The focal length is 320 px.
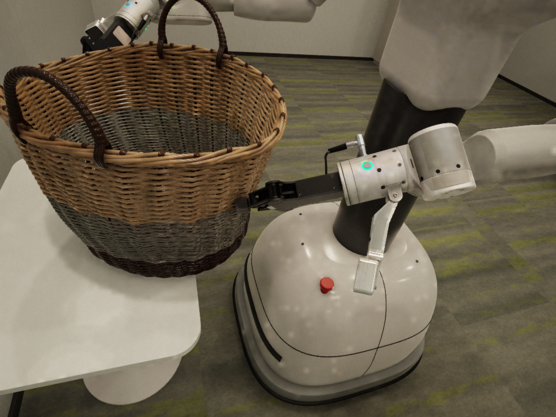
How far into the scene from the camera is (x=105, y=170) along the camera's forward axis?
1.245 feet

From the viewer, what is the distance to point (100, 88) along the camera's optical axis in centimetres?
63.7

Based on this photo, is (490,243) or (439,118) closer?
(439,118)

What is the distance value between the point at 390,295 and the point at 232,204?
1.812ft

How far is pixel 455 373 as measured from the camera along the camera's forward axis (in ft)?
3.73

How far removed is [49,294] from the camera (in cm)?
55.4

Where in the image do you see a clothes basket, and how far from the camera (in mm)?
[181,191], 407 mm

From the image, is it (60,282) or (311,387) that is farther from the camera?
(311,387)

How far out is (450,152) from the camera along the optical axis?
1.213ft

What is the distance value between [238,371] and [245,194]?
80.3cm

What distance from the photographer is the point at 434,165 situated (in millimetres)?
375

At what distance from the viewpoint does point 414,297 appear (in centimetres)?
85.6

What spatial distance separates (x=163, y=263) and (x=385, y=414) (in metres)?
0.89

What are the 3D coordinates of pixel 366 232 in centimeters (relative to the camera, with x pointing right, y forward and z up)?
(22.1, 80.5, -5.9)

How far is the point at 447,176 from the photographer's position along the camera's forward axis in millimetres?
366

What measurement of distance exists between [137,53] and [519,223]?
6.788 ft

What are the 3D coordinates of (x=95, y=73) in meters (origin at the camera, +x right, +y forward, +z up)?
(-0.351, 0.623, 0.259)

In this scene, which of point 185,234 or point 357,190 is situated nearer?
point 357,190
